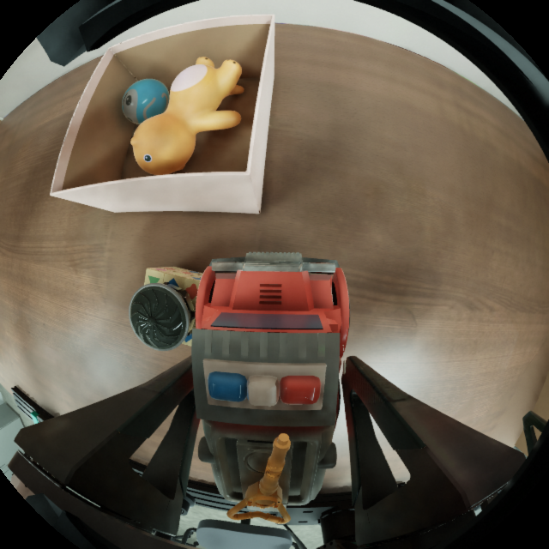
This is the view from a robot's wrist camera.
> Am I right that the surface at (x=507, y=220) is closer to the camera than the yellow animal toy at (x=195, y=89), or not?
no
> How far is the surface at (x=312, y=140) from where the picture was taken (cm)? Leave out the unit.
22.0
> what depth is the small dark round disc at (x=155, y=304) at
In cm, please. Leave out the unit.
14.6
